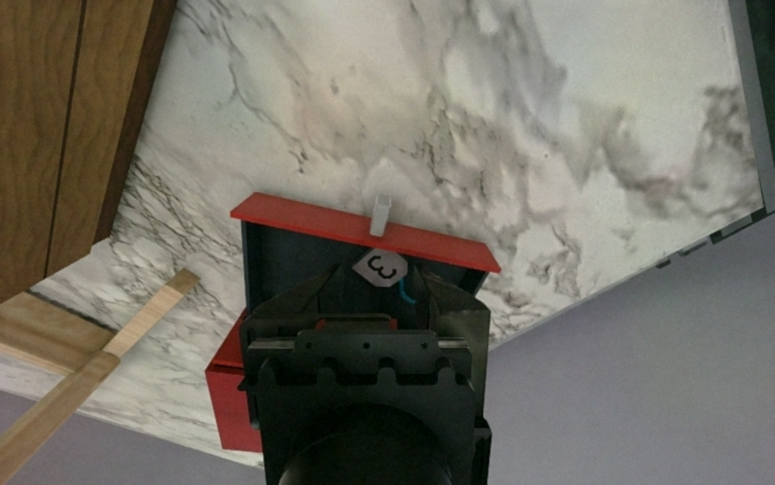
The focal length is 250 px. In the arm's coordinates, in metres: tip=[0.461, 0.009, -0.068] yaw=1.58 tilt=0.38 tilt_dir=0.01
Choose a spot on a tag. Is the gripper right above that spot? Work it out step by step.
Tag: at (374, 268)
Where the gripper would land: (379, 274)
Error right in the image ≈ -0.003 m
Error up in the image ≈ 0.006 m
Image right, in the arm's axes = (cos(yaw), sin(yaw)) = (cos(1.58), sin(1.58)) = (-0.009, 1.000)
Image up, in the arm's axes = (-sin(yaw), cos(yaw)) = (-1.000, -0.009)
Move = error right × image right + error up × image up = -0.003 × (-0.009, 1.000) + 0.006 × (-1.000, -0.009) = (-0.006, -0.003) m
Goal = tip + move = (0.461, 0.009) + (-0.006, -0.003) = (0.455, 0.006) m
Length of the move = √((-0.006)² + (-0.003)²) = 0.007 m
Lined up (within 0.02 m)? 0.007 < 0.02, so yes
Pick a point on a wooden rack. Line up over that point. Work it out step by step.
Wooden rack: at (90, 356)
Where the gripper would land: (379, 274)
Error right in the image ≈ -0.260 m
Error up in the image ≈ -0.083 m
Image right, in the arm's axes = (cos(yaw), sin(yaw)) = (cos(1.58), sin(1.58)) = (-0.009, 1.000)
Image up, in the arm's axes = (-sin(yaw), cos(yaw)) = (-1.000, -0.009)
Move = error right × image right + error up × image up = -0.260 × (-0.009, 1.000) + (-0.083) × (-1.000, -0.009) = (0.085, -0.259) m
Goal = tip + move = (0.461, 0.009) + (0.085, -0.259) = (0.546, -0.250) m
Length of the move = √(0.085² + (-0.259)²) = 0.273 m
Already lined up (within 0.02 m)? 0.273 ≥ 0.02, so no
